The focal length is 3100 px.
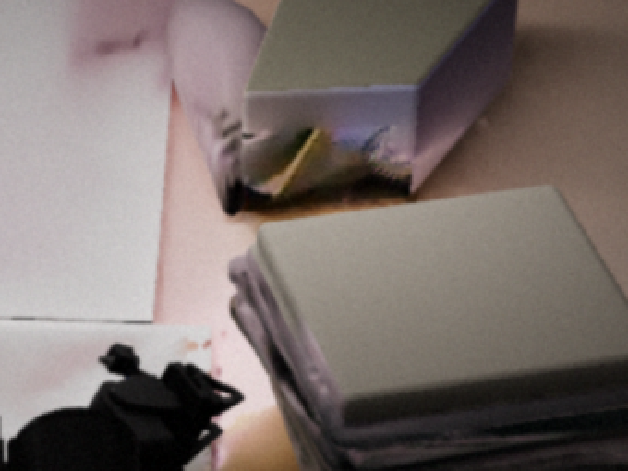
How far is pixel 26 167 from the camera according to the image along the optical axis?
4.193 meters

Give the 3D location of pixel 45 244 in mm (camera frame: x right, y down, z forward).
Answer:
(-353, 12, 4064)

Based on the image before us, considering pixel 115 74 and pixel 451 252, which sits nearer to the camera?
pixel 451 252

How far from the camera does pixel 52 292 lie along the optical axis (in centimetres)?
398.9

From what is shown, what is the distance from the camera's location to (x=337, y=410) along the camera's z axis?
336.8cm

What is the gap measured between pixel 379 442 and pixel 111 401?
0.320 m

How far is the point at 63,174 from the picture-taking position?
4.182m

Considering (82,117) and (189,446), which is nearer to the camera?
(189,446)

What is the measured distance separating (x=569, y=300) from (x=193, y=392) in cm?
46.1

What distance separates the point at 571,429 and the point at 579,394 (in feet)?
0.144

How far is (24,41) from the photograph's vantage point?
4420mm

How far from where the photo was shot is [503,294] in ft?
11.401

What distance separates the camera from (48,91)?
4328mm

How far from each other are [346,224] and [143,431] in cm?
46.4

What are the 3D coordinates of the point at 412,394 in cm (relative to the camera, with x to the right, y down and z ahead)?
(10.6, 17.1, 334.5)

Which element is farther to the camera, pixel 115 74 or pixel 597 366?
pixel 115 74

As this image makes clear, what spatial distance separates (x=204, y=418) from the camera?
3307 millimetres
